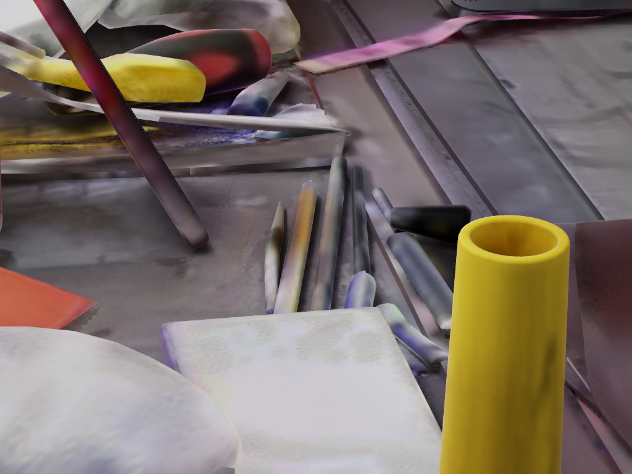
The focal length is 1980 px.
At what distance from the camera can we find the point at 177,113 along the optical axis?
2.681 ft

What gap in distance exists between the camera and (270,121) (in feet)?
2.706

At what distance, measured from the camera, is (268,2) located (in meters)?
0.915

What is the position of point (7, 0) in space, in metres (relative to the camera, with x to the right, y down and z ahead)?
(-0.135, -0.103, 0.865)

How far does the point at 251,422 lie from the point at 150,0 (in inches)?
13.34

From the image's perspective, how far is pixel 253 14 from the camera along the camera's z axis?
910 mm

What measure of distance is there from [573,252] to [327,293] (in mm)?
88

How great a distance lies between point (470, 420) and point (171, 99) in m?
0.374

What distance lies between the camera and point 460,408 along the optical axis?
1.571 ft

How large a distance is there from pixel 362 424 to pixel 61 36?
0.190 m

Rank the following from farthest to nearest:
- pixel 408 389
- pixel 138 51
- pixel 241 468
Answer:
pixel 138 51, pixel 408 389, pixel 241 468

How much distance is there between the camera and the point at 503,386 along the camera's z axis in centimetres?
47.1

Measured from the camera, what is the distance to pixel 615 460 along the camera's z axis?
602 mm

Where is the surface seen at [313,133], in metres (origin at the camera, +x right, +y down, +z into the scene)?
(-0.001, -0.043, 0.822)

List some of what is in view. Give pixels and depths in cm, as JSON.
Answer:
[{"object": "yellow tube stand", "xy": [526, 289], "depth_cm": 46.1}, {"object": "pink strip", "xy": [436, 34], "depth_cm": 94.4}, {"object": "yellow tool handle", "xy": [174, 76], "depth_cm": 82.2}, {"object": "dark red bar", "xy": [143, 150], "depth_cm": 71.2}, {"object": "thin light grey strip", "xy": [308, 128], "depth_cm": 82.1}]

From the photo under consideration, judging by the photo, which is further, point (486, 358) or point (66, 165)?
point (66, 165)

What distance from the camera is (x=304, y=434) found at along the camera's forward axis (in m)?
0.585

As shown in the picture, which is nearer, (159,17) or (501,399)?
(501,399)
